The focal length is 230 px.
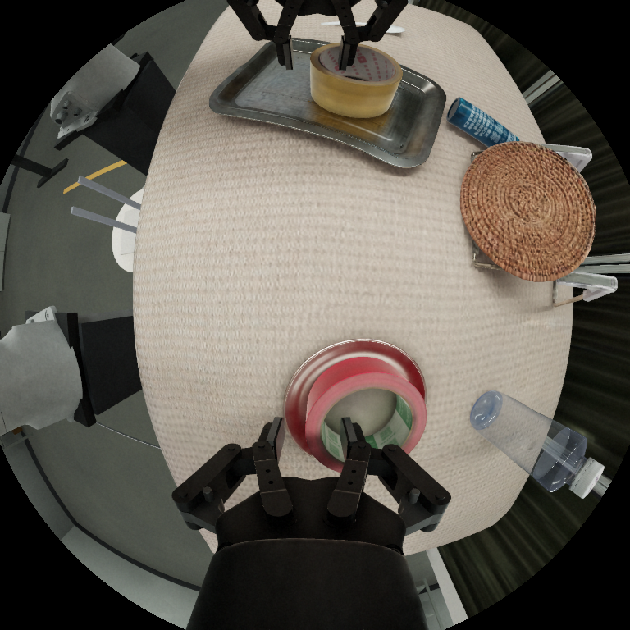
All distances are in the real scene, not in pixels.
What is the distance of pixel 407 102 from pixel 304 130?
0.470 ft

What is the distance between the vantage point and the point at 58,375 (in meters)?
0.164

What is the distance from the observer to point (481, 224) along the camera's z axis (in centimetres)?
18.1

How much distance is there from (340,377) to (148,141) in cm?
55.9

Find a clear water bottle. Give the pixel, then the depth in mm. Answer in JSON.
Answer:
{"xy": [529, 429], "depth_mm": 129}

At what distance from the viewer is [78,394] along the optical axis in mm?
194

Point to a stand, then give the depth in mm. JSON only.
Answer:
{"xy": [567, 280], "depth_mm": 121}

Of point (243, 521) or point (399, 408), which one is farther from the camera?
point (399, 408)

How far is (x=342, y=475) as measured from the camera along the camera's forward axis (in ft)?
0.319

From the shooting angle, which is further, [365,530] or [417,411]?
[417,411]

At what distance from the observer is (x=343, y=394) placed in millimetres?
165

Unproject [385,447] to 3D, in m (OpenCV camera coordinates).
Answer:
(0.044, 0.082, 0.125)

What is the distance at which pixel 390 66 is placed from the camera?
0.136 metres

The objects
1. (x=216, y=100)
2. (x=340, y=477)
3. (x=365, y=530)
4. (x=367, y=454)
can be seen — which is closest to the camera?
(x=365, y=530)

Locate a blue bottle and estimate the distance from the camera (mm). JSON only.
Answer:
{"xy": [492, 129], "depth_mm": 155}

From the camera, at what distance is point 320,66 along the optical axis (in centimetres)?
13.1

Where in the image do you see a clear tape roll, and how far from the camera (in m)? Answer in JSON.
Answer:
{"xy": [377, 102], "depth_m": 0.159}

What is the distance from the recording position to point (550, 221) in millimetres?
126

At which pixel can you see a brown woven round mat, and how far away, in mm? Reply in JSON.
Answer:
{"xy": [537, 213], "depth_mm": 135}

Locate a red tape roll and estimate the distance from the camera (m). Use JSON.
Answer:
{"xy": [408, 436], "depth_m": 0.170}

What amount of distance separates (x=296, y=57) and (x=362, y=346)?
0.379 meters

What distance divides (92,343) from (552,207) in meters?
0.577

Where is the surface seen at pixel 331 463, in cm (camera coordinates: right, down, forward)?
(1.4, 12.5, 17.1)
